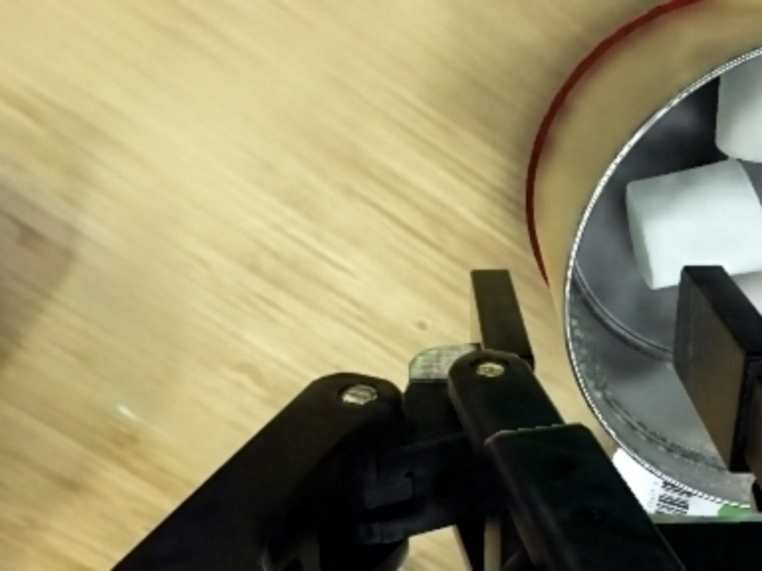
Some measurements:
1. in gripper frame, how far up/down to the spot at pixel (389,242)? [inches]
down: 1.1
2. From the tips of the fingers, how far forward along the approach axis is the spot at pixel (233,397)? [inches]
4.4
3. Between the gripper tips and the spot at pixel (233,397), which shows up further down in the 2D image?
the spot at pixel (233,397)
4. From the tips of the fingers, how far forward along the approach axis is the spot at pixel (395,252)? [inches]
4.4
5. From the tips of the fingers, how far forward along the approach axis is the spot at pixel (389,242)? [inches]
4.4
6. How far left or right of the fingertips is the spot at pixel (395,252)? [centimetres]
left: 4.0
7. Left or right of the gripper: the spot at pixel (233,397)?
left
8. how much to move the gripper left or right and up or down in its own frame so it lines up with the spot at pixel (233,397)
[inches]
left: 3.8, then down: 3.3
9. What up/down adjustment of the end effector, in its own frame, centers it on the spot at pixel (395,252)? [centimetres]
down: 3.1
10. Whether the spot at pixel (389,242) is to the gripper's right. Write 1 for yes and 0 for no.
0
